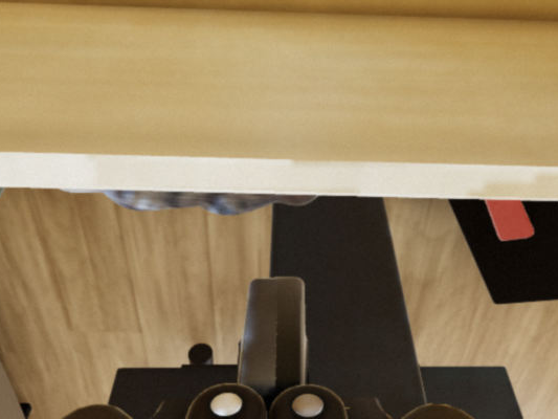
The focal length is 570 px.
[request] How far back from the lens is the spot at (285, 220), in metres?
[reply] The camera is 0.385 metres from the spot at (285, 220).
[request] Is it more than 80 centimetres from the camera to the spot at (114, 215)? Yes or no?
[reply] yes
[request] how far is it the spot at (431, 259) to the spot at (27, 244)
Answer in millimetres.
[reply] Close to 924 millimetres.
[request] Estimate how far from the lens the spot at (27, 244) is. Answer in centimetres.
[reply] Around 131.0 centimetres.
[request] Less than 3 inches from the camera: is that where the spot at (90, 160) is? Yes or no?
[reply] no
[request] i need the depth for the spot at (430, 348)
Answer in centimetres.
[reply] Looks like 152.4 centimetres.
